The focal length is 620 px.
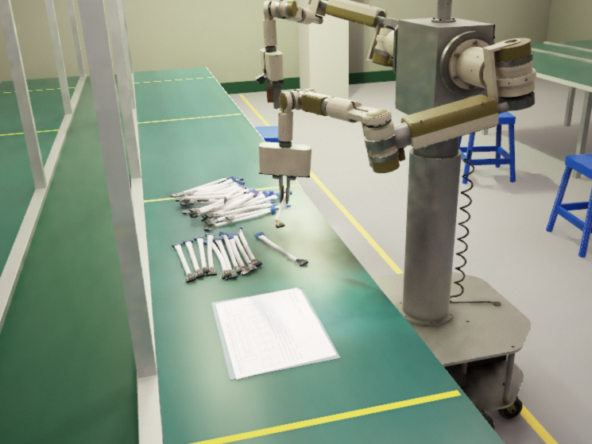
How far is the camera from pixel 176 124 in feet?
10.278

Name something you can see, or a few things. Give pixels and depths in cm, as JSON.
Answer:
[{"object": "harness", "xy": [223, 223], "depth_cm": 190.4}, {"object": "white paper sheets", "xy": [292, 331], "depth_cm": 135.1}, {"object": "white cable", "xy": [254, 193], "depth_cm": 203.2}]

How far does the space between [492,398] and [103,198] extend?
1.492 metres

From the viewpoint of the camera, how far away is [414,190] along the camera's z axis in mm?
1913

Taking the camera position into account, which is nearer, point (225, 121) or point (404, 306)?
point (404, 306)

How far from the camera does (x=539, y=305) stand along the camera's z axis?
2.830m

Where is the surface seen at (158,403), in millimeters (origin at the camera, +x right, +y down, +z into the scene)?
(-252, 333, 1131)

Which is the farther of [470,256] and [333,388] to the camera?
[470,256]

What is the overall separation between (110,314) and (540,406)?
1567 mm

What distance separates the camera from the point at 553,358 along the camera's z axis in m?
2.458

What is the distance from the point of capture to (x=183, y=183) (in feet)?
7.528

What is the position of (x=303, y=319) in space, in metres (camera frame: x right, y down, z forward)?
(0.016, 0.221, 1.394)

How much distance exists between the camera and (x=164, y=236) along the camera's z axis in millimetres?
1853

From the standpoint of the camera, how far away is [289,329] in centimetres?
136.0

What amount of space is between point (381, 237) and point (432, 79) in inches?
76.17

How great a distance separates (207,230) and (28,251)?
1.714 feet

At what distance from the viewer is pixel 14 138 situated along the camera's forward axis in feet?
9.740

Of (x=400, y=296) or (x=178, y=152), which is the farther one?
(x=178, y=152)
